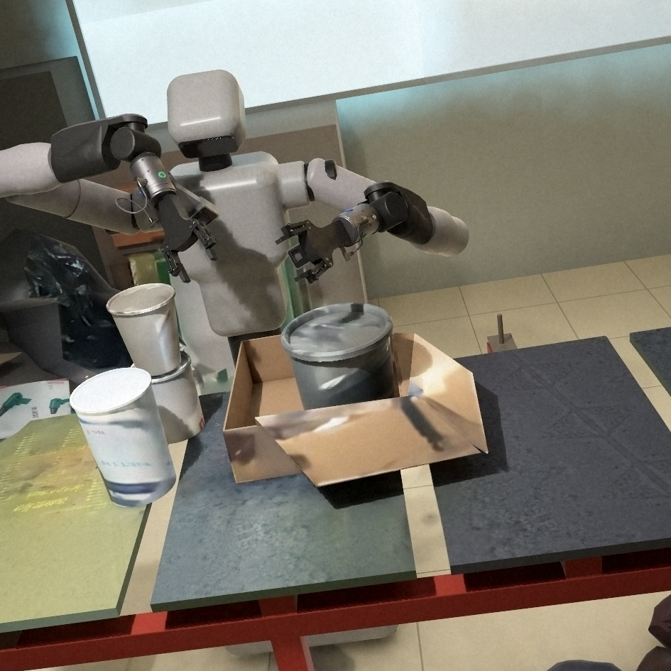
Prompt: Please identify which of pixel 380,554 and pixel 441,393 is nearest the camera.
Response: Pixel 380,554 is in front.

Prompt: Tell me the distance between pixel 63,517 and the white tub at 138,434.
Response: ~0.22 meters

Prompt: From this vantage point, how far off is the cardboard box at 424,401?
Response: Its depth is about 1.40 meters.

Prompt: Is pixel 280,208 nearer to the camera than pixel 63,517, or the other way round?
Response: Pixel 63,517 is closer.

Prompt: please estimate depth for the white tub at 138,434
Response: Roughly 1.39 meters from the viewpoint.

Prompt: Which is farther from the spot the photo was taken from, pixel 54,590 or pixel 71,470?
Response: I'd go with pixel 71,470.

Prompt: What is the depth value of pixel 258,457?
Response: It's roughly 1.44 meters from the lens.

